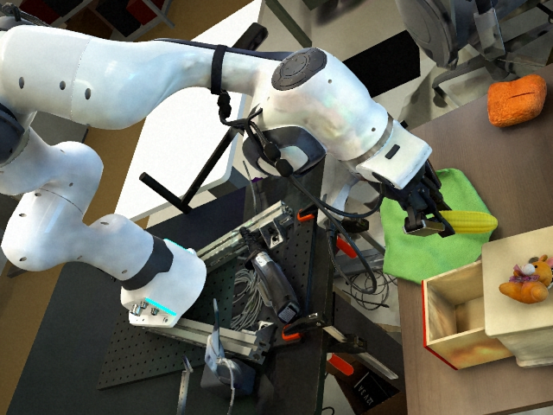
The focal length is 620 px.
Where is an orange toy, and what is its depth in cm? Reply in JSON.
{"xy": [530, 285], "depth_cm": 79.3}
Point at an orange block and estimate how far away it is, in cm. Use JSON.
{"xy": [527, 95], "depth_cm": 109.9}
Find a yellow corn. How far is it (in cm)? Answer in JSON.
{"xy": [474, 220], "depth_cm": 89.2}
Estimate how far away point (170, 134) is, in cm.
200.5
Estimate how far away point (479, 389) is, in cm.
91.1
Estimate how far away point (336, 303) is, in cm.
132.5
